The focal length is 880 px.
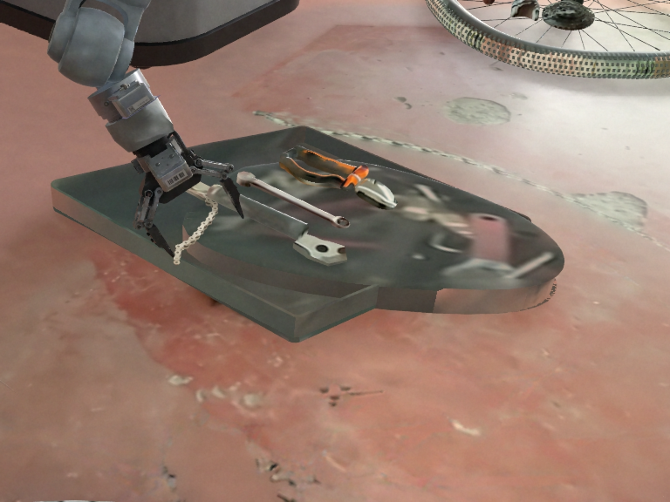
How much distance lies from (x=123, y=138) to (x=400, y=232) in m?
0.413

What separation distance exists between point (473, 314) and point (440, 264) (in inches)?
3.20

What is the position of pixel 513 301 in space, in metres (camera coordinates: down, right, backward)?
(0.070, 0.246, -1.212)

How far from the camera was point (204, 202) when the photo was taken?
51.11 inches

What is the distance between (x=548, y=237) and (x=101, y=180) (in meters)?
0.675

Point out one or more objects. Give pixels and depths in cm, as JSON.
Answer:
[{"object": "silver ring spanner", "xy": [244, 179], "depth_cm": 132.3}, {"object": "grey handled chain whip", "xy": [338, 254], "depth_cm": 120.4}, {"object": "large black bike wheel", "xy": [550, 57], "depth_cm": 184.5}, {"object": "dark grey gear cassette", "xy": [563, 14], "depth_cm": 196.3}, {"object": "orange handled pliers", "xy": [375, 188], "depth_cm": 133.9}]

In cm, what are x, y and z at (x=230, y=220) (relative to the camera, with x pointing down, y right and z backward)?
(-4.3, -14.9, -125.6)

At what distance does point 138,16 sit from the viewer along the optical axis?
3.576 feet

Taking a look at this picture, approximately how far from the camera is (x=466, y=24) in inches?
76.09

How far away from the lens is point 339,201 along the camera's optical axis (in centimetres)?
131.9

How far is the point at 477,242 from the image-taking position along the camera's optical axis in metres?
1.266

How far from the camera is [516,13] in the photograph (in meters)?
1.995

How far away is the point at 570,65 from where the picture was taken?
1842 mm

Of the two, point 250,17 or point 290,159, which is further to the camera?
point 250,17

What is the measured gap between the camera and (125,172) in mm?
1351

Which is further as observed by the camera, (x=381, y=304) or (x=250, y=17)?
(x=250, y=17)

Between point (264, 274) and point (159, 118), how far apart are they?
25.2 cm
